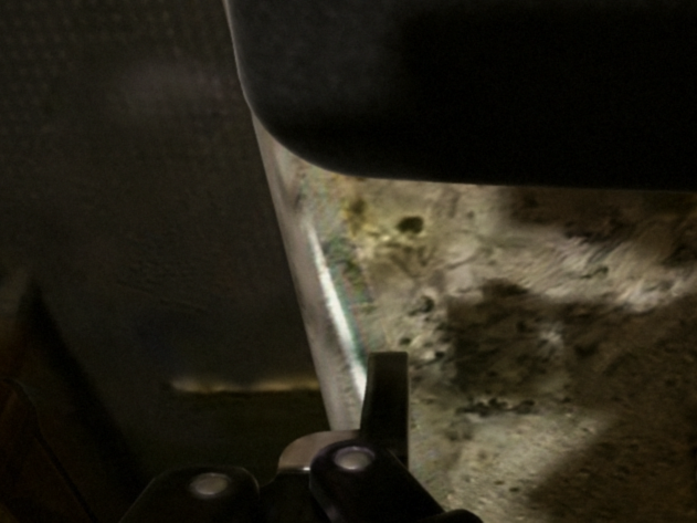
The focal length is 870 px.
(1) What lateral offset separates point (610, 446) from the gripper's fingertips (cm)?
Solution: Right: 4.5 cm.
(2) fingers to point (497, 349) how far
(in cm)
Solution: Approximately 12.8 cm.
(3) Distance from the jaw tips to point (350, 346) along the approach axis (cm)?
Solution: Approximately 12.2 cm.
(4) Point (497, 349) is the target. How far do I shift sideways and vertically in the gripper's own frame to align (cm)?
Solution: Left: 0.2 cm; down: 4.4 cm.
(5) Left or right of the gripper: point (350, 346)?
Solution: Left.
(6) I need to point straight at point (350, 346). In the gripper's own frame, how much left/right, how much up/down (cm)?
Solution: Left: 5.3 cm; down: 4.3 cm.
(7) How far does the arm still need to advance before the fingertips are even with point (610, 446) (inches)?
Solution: Approximately 5.7 in.
